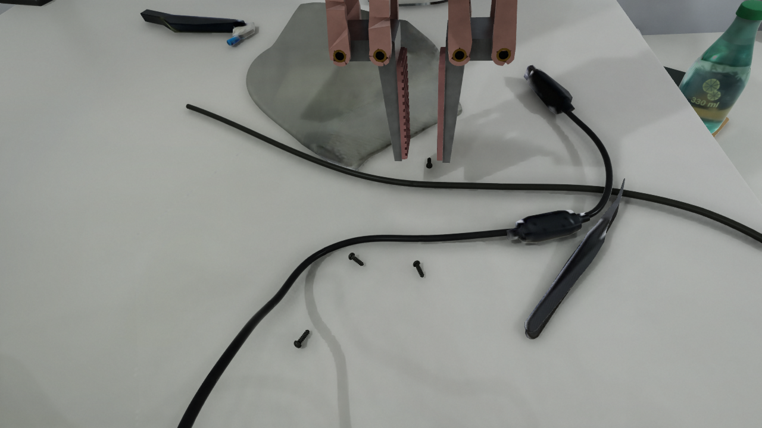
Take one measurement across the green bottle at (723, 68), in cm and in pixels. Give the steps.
Real size ≈ 6.2 cm
Opposite edges: (701, 54), (746, 83)
Apparent size = √((746 - 701)² + (83 - 54)²) = 54 px
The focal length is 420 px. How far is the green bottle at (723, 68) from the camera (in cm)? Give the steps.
Distance = focal length · real size / apparent size = 420 · 6.2 / 54 = 48.2 cm
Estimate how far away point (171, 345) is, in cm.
19.9
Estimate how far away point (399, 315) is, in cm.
19.9
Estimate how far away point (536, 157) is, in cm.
26.6
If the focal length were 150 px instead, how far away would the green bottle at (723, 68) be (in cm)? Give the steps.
Distance = focal length · real size / apparent size = 150 · 6.2 / 54 = 17.2 cm
